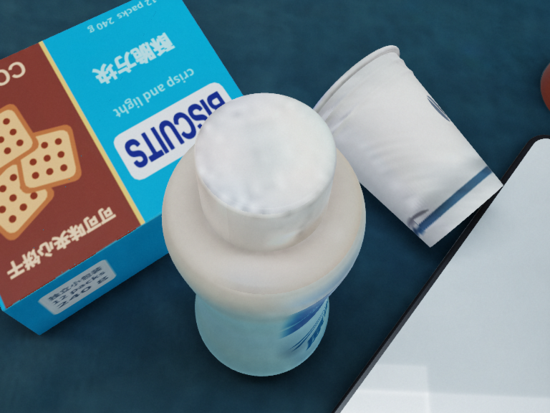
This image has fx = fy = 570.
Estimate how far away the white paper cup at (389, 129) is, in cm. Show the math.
Real size ≈ 9.7 cm
Endpoints: (345, 72), (461, 222)
Apparent size = sqrt((461 - 345)^2 + (222 - 72)^2) = 190 px
Distance = focal length * real size / apparent size = 570 * 9.7 / 190 = 29.1 cm
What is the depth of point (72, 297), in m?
0.293
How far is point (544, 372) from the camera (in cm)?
30.0
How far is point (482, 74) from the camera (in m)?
0.389
